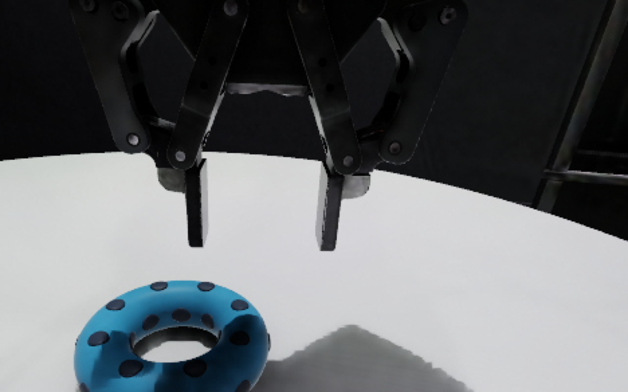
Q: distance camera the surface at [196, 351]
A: 21.2 centimeters
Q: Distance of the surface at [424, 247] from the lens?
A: 37.4 centimeters
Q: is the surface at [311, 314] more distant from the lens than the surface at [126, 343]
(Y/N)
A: Y
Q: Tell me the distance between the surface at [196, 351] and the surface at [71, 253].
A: 16.0 centimeters
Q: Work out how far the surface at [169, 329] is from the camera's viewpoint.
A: 22.6 centimeters
